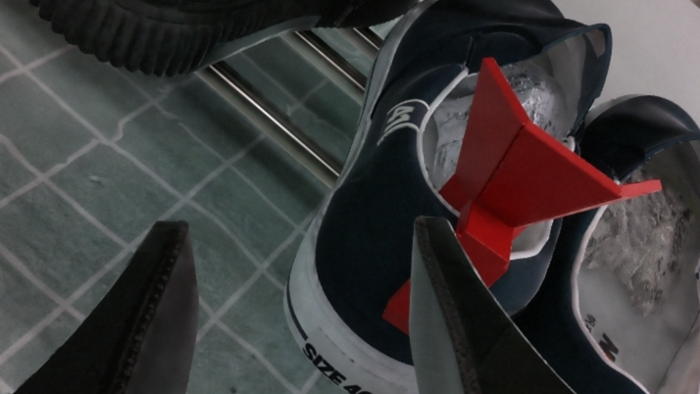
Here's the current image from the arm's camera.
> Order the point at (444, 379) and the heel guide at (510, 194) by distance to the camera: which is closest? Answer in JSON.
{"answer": "point at (444, 379)"}
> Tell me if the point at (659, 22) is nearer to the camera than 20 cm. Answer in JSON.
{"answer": false}
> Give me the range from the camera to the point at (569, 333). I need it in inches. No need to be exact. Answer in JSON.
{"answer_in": 9}
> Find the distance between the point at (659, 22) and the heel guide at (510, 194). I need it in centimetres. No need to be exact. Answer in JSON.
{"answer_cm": 46}
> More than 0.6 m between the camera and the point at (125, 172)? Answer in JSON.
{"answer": false}
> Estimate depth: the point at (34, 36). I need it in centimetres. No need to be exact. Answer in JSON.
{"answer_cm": 39}
